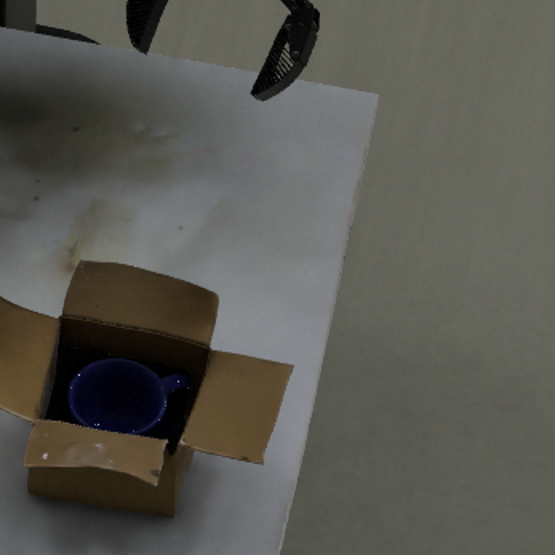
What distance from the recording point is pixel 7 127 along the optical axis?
2879mm

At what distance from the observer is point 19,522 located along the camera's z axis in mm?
2591

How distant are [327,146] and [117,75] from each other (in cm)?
21.3

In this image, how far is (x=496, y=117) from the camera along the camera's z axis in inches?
154.11

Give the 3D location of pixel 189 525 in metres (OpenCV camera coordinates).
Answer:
(-0.075, 0.210, 2.601)

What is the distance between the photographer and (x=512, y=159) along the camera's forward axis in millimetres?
3871

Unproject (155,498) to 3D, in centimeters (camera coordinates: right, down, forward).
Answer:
(-10.2, 18.6, 258.4)

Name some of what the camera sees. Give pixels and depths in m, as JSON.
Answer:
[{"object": "open brown cardboard box", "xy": [173, 328], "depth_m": 2.601}]

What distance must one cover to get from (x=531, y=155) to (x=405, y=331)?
0.337 metres

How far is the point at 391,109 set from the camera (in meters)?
3.909

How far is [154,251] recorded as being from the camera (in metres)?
2.787

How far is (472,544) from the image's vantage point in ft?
11.459

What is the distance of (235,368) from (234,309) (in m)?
0.180

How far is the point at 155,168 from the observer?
285.7 cm
